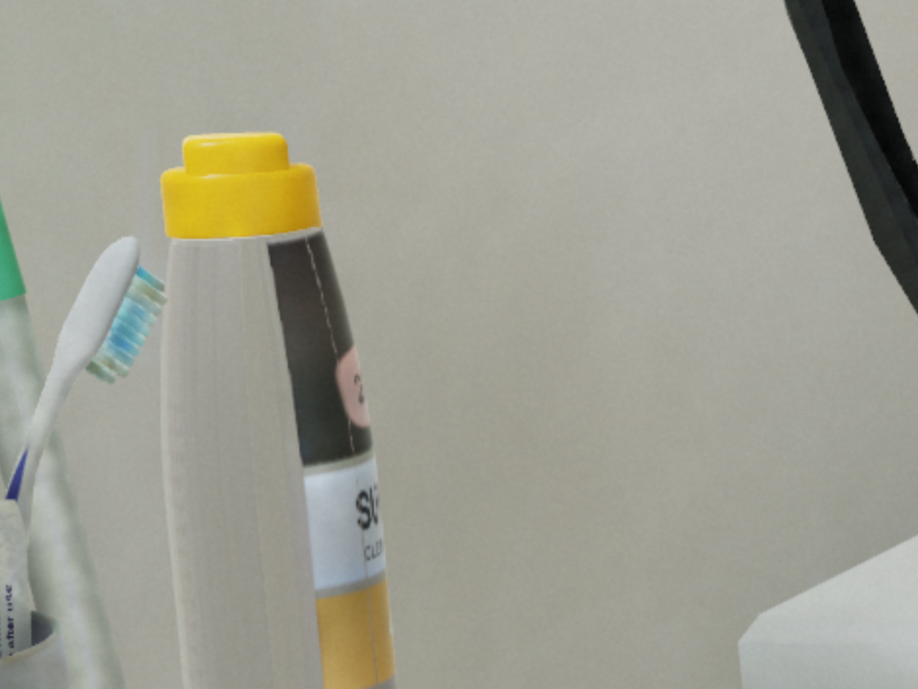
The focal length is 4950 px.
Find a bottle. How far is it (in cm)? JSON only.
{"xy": [321, 611], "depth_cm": 108.8}
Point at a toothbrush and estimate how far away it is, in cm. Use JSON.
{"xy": [102, 329], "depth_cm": 100.8}
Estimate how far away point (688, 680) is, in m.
1.729
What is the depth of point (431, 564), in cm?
159.0
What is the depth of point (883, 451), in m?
1.868
